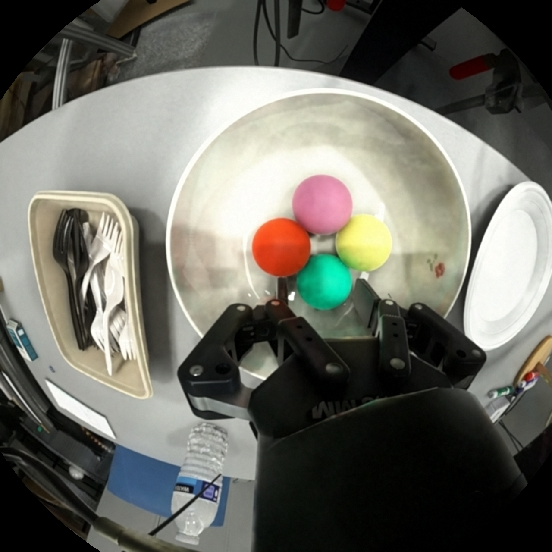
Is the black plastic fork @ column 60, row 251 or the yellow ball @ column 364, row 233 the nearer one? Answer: The yellow ball is nearer the lens.
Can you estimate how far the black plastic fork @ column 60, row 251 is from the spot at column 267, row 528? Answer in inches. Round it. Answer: ~10 in
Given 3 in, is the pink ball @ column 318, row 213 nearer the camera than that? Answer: No.
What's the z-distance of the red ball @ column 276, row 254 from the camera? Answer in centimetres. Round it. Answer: That's 13 cm.
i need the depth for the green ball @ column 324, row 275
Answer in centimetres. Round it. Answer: The green ball @ column 324, row 275 sits about 14 cm away.
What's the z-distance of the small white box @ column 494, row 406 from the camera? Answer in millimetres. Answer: The small white box @ column 494, row 406 sits about 292 mm away.
